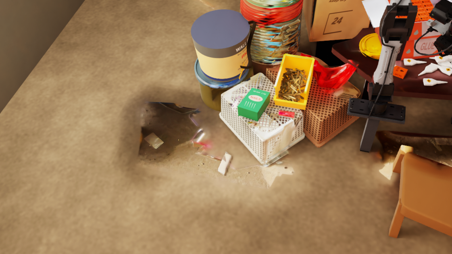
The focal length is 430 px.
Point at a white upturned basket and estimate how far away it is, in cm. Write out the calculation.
Position in the image: (288, 130)
Edge pixels: (235, 86), (290, 147)
Apparent size = √((290 − 235)² + (147 − 86)²) = 82 px
Physical size ≈ 37.4 cm
Distance from the camera = focal length × physical size / apparent size = 430 × 37.4 / 82 = 196.1 cm
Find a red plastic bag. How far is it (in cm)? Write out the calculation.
Position in the image: (338, 75)
Edge pixels: (332, 88), (334, 67)
Apparent size = √((334 − 332)² + (88 − 67)²) = 21 px
Physical size ≈ 9.6 cm
Distance from the camera = focal length × physical size / apparent size = 430 × 9.6 / 21 = 196.6 cm
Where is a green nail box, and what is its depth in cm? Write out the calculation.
Position in the image: (251, 109)
Edge pixels: (245, 117), (262, 90)
Apparent size = √((262 − 245)² + (117 − 90)²) = 32 px
Physical size ≈ 14.0 cm
Distance from the camera = focal length × physical size / apparent size = 430 × 14.0 / 32 = 188.1 cm
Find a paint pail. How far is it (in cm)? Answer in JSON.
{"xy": [226, 59], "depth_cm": 188.4}
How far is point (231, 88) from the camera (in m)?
2.019
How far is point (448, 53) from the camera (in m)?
1.556
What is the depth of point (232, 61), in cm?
190.1
